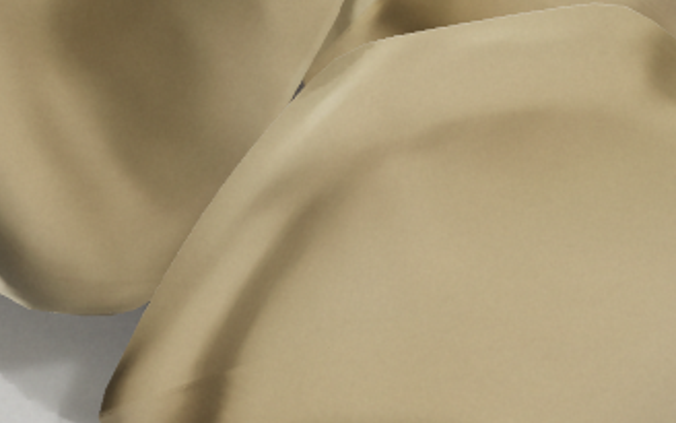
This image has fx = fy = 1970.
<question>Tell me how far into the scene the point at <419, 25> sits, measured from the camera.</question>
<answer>267 mm</answer>
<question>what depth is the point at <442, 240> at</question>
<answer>218 mm</answer>
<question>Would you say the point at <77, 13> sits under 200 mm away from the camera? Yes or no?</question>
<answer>no</answer>
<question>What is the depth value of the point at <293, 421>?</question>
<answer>210 mm</answer>
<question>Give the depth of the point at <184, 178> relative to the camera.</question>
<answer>241 mm</answer>
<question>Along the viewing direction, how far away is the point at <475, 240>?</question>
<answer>219 mm</answer>
